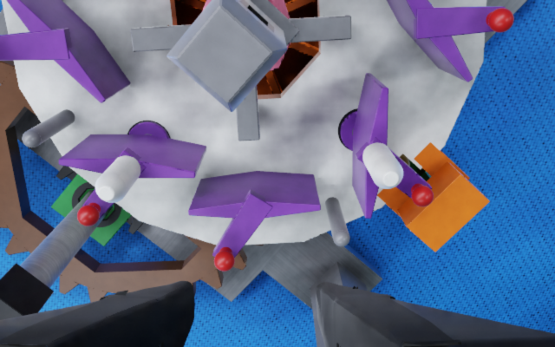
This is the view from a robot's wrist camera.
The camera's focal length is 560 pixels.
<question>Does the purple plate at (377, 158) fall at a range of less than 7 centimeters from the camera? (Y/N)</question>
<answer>N</answer>
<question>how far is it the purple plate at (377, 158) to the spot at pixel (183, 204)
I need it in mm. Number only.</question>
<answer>78</answer>
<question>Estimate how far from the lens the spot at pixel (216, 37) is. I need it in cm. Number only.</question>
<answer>9.7</answer>
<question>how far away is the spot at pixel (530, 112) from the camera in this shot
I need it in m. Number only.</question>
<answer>0.259</answer>
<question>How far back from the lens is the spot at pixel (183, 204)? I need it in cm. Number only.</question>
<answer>19.3</answer>
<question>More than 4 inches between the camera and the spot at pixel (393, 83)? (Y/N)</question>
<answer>Y</answer>
